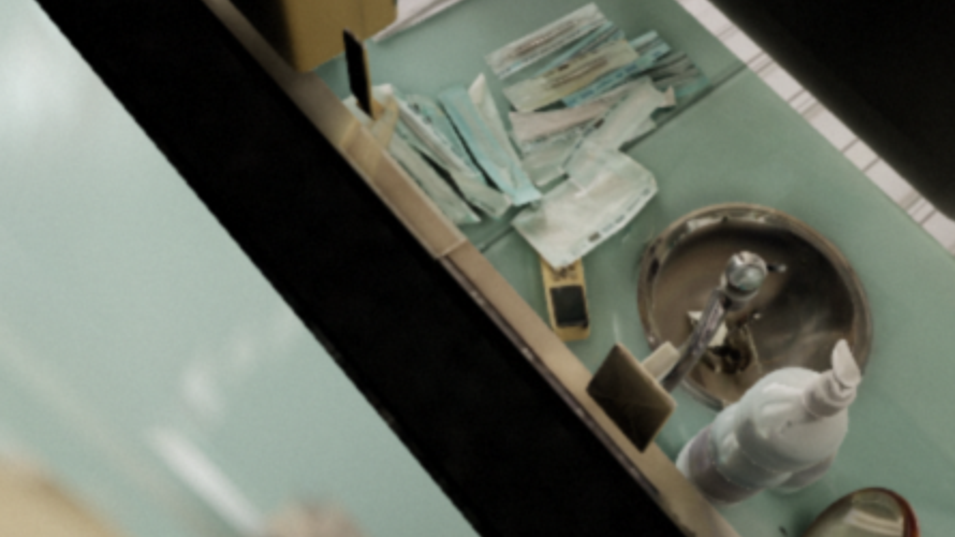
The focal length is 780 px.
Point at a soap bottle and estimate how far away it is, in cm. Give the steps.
Location: (782, 443)
Edge pixels: (751, 386), (798, 472)
Size in pixels = sqrt((798 - 751)^2 + (472 - 386)^2) = 98 px
Actual size: about 8.1 cm
Distance from the camera = focal length * actual size / size in pixels = 780 * 8.1 / 98 = 64.5 cm
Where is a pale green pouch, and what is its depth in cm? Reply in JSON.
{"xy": [548, 168], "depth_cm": 95.6}
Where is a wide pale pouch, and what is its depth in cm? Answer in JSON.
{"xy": [580, 230], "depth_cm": 90.8}
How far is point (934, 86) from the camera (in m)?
0.29
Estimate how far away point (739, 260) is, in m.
0.73
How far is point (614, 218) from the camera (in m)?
0.93
